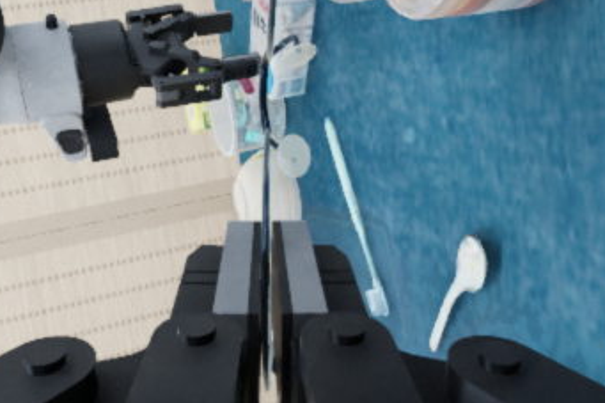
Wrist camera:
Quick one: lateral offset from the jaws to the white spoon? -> right by 14.3 cm
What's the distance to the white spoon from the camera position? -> 42.7 cm
